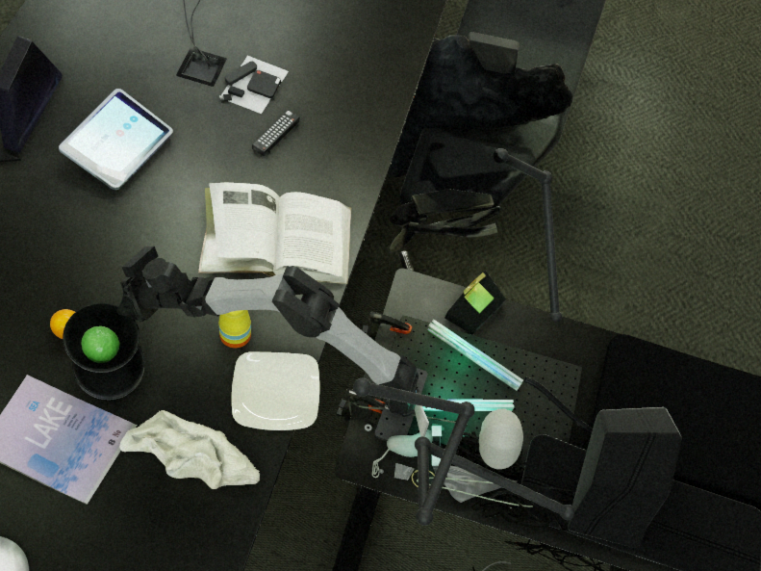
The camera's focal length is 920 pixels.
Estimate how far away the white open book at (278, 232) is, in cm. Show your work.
True size: about 38.1 cm
Edges: (206, 227), (350, 237)
Size in the image = sqrt((350 - 206)^2 + (237 - 227)^2) = 144 px
Distance from the camera = focal length * true size / size in the image = 920 * 38.1 / 144 = 243.4 cm
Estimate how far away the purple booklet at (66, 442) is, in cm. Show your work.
True size: about 29.0 cm
Edges: (3, 411), (111, 465)
Size in the image = sqrt((111 - 3)^2 + (465 - 411)^2) = 121 px
Distance from the camera = focal length * true size / size in the image = 920 * 29.0 / 121 = 220.5 cm
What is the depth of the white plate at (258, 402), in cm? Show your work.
True size: about 21.0 cm
Edges: (232, 391), (319, 391)
Size in the image = 319 - 232 = 87 px
Distance from the camera = focal length * true size / size in the image = 920 * 21.0 / 87 = 222.1 cm
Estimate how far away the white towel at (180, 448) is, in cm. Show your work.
True size: about 32.5 cm
Edges: (130, 429), (259, 478)
Size in the image = sqrt((259 - 130)^2 + (478 - 429)^2) = 138 px
Distance from the camera = focal length * true size / size in the image = 920 * 32.5 / 138 = 216.7 cm
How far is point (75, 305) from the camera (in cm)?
231.9
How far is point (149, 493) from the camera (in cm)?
210.1
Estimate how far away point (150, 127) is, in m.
2.570
